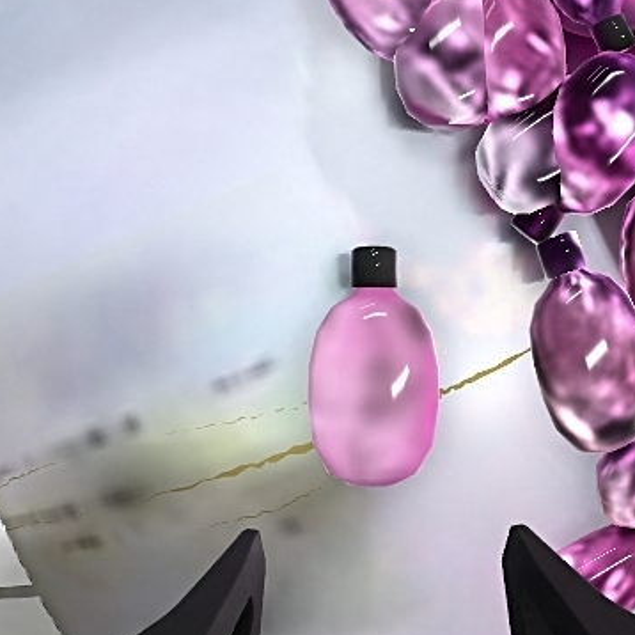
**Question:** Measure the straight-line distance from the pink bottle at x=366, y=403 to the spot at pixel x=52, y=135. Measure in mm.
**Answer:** 159 millimeters

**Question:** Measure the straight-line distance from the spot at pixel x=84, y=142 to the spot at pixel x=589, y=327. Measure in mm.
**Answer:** 193 millimeters

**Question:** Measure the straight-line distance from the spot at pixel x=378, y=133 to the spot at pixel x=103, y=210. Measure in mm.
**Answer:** 106 millimeters

